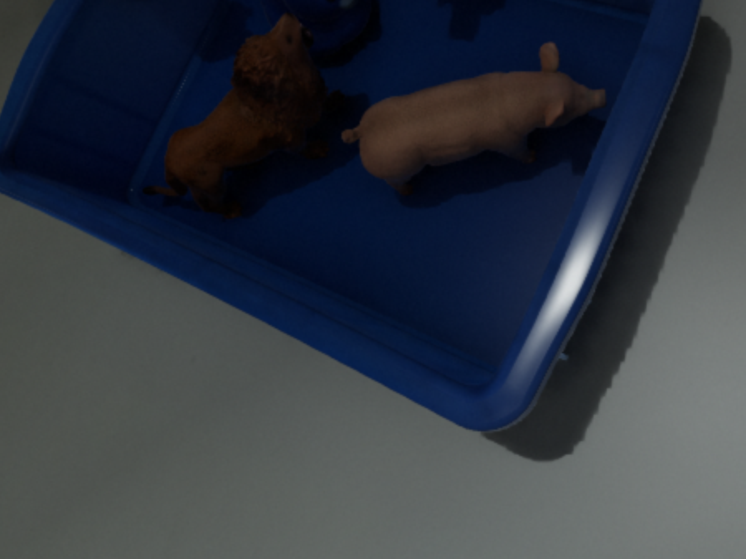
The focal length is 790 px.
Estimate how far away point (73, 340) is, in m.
0.373
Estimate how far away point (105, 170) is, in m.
0.355
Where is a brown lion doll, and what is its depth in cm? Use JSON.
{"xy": [259, 78], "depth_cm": 28.5}
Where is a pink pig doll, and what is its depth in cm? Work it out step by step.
Position in the image: (398, 120)
Opposite edges: (363, 163), (586, 86)
Apparent span = √((586 - 363)² + (163 - 86)²) = 236 px
Physical span ≈ 8.7 cm
Distance = focal length × physical span / apparent span = 790 × 8.7 / 236 = 29.1 cm
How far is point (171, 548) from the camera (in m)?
0.322
